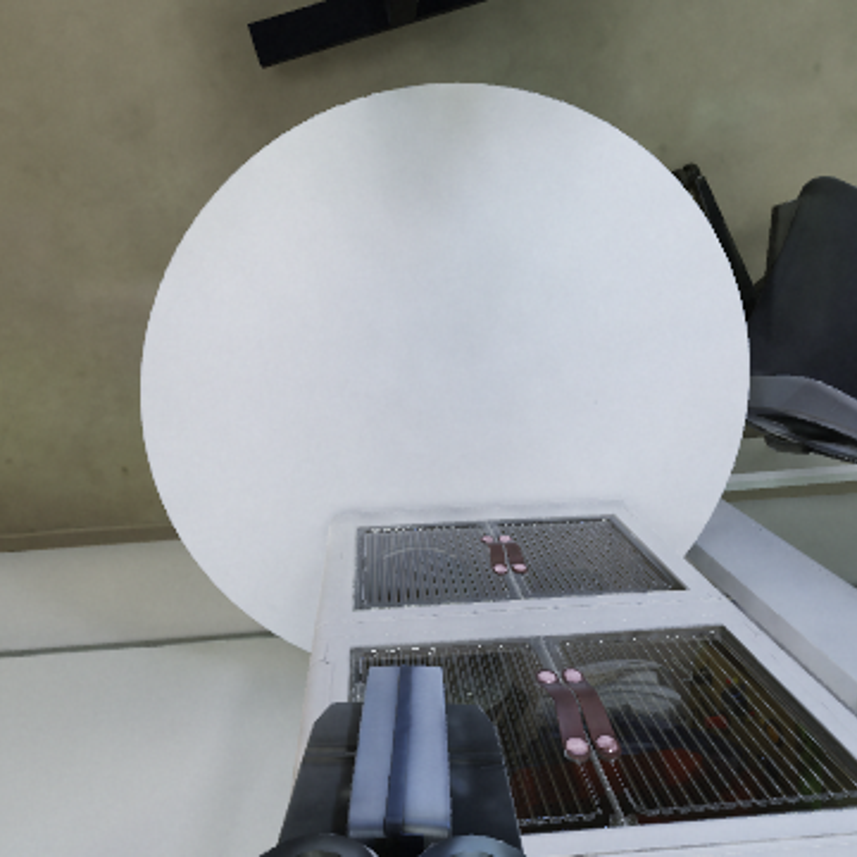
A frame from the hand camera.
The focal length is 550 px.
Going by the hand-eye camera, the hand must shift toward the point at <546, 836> down.
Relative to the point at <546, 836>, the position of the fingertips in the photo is higher.
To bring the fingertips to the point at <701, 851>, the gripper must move 19 cm right, 23 cm down and 27 cm forward.
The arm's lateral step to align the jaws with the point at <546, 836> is 9 cm right.
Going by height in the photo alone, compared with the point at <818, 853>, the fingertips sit higher.
